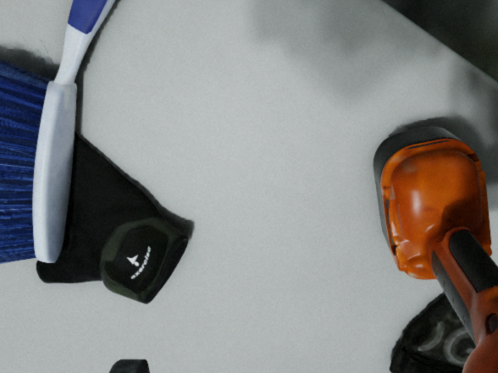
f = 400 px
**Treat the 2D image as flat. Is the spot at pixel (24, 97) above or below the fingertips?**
above

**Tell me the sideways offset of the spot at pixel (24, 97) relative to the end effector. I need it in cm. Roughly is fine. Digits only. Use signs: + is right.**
-21

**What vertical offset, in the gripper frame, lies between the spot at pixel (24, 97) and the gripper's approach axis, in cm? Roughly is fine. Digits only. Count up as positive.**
3

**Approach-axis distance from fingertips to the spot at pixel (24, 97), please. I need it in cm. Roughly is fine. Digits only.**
23

